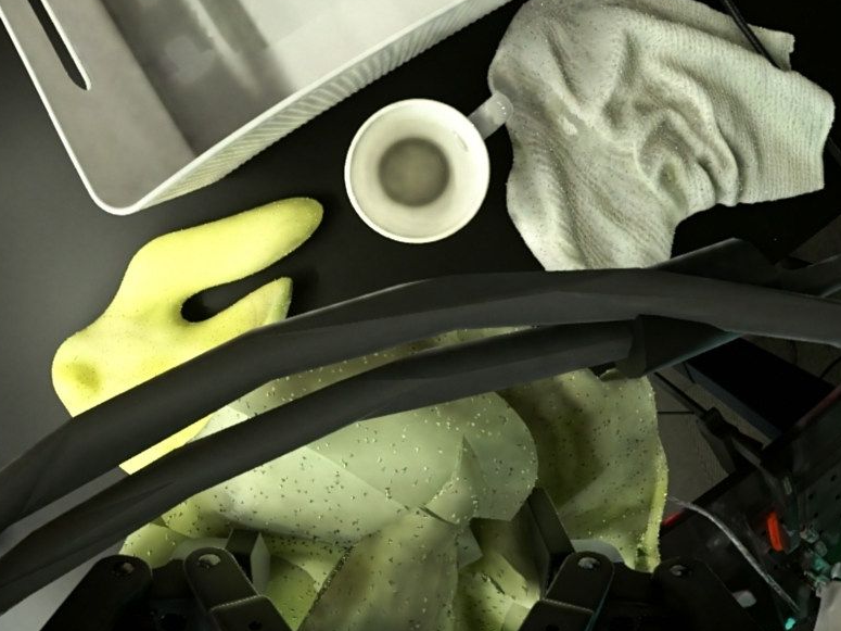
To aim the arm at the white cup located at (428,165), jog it 29 millimetres right and 115 millimetres up.
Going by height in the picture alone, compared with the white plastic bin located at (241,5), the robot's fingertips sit lower.
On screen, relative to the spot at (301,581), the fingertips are higher.
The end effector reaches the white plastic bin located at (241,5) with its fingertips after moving 113 millimetres left, 243 millimetres up and 287 millimetres forward.
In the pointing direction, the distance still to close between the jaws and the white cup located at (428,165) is 287 millimetres.
